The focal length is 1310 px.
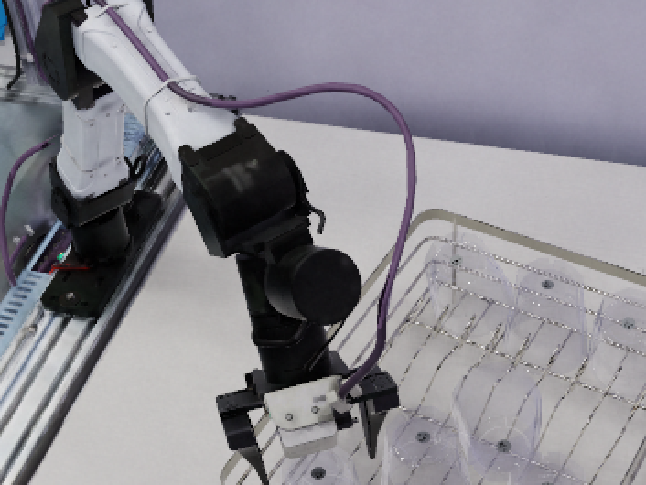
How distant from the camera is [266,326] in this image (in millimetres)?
1034

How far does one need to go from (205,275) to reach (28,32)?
456 mm

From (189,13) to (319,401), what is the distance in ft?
2.639

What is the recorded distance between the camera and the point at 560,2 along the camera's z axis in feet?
4.834

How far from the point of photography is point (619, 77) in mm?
1519

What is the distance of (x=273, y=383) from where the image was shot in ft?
3.436

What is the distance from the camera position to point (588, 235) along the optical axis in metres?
1.473

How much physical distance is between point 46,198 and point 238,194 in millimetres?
670

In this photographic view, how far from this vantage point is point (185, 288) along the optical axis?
4.807 feet

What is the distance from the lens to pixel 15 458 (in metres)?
1.318

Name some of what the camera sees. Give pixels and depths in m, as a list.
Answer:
- wire dish rack [641,279]: 1.268 m

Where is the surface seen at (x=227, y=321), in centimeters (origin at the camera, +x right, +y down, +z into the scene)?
(-10.3, 8.5, 142.3)

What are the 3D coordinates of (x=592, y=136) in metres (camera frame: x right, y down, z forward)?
(0.324, -0.128, 1.588)

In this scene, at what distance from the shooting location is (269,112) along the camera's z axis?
172.0 centimetres

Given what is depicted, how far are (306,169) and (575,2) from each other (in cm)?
37.4
